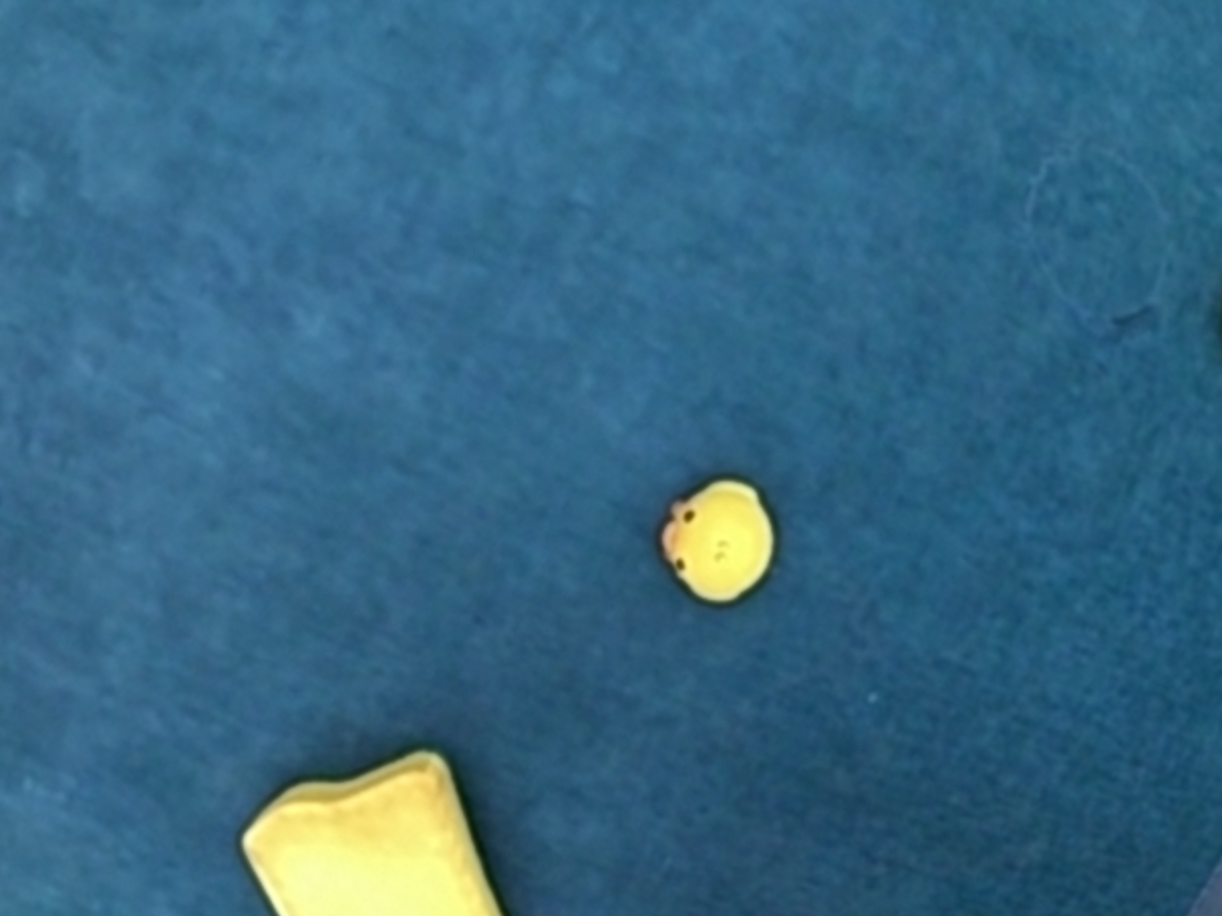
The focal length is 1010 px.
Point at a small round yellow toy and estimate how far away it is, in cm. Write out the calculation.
Location: (713, 558)
Edge pixels: (696, 495), (743, 589)
Span in pixels = √((743 − 696)² + (589 − 495)²) = 105 px
Real span ≈ 3.2 cm
Distance = focal length × real span / span in pixels = 1010 × 3.2 / 105 = 30.8 cm
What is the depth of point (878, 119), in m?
0.316
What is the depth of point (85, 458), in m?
0.326
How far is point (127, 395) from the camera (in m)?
0.324
